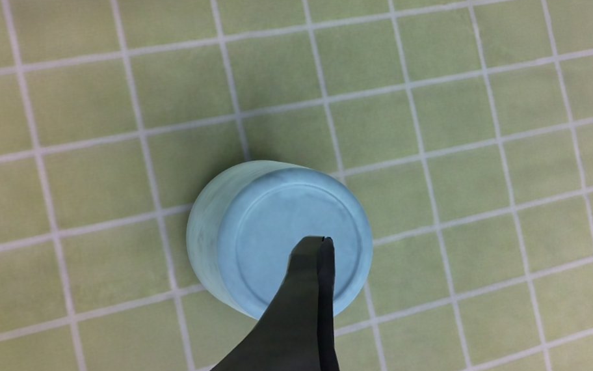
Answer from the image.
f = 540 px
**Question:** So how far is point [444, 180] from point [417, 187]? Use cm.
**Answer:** 1.6

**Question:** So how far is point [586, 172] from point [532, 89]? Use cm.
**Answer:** 5.8

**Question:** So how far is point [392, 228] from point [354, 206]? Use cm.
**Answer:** 9.8

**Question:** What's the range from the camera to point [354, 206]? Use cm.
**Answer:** 19.4

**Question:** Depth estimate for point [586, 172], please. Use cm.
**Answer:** 31.2

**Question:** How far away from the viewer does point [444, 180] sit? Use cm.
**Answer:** 29.4

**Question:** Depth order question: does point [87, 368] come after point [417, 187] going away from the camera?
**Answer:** no

